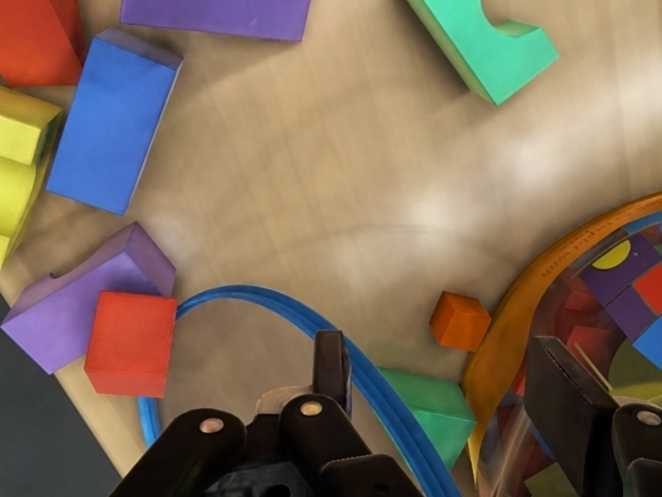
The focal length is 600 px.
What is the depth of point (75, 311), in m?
0.302
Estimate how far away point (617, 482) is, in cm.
11.7
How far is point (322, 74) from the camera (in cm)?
30.9
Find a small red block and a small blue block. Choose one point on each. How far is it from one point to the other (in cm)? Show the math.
Small red block: pixel (129, 367), depth ≈ 27.3 cm
Small blue block: pixel (138, 68), depth ≈ 25.9 cm
Gap across the image ≈ 13.3 cm
Depth gap = 27.3 − 25.9 = 1.4 cm
Distance = √(gap across the image² + depth gap²) = √(13.3² + 1.4²) = 13.4 cm
